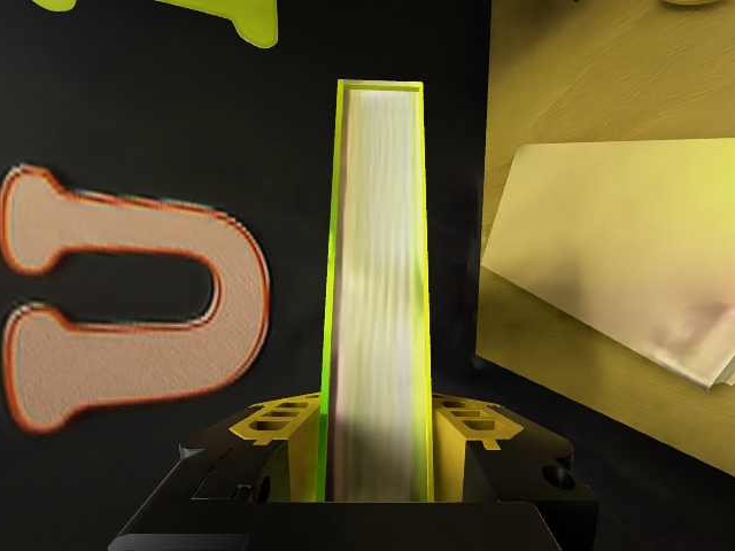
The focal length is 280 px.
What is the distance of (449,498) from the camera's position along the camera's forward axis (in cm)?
8.2

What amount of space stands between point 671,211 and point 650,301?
75 mm

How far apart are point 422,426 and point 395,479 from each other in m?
0.019

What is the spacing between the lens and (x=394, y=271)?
0.353ft

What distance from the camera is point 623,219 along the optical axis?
9.84 inches

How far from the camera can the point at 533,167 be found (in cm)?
34.2

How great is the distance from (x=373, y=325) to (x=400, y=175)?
0.063 m

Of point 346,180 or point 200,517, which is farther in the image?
point 346,180

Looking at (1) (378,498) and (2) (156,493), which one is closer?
(2) (156,493)

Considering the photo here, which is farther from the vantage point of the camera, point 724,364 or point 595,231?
point 595,231

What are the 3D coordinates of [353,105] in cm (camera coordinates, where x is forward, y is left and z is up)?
(12.3, 0.6, 7.6)

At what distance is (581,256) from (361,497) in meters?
0.313

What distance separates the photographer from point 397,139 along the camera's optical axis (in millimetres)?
119

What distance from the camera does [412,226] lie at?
0.364 feet

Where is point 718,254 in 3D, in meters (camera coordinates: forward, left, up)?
(0.194, -0.256, 0.016)

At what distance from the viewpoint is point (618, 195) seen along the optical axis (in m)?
0.254

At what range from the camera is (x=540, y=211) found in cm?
33.2
